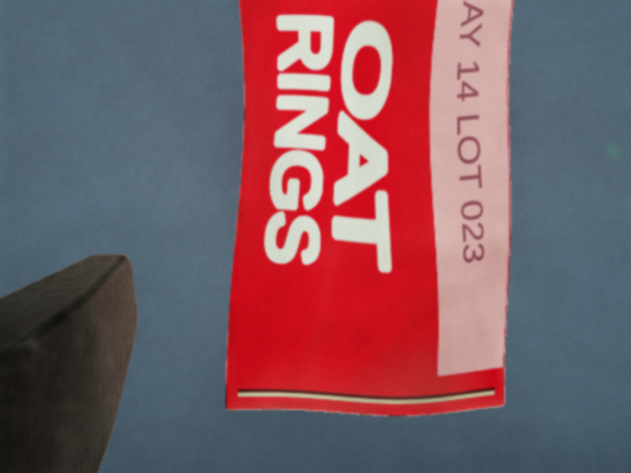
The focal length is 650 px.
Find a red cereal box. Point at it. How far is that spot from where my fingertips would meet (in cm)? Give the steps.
Where the fingertips would meet: pixel (424, 306), depth ~ 8.0 cm
Red cereal box: pixel (361, 99), depth ~ 8.4 cm
Ahead = object depth - fingertip depth = 8.4 - 8.0 = 0.4 cm
Right of the fingertips ~ -0.7 cm
Down from the fingertips ~ -2.6 cm
Straight-line distance = sqrt(ahead**2 + right**2 + down**2) = sqrt(0.4**2 + (-0.7)**2 + (-2.6)**2) = 2.7 cm
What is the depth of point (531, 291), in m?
0.216
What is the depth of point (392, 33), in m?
0.083
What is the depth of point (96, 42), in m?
0.204
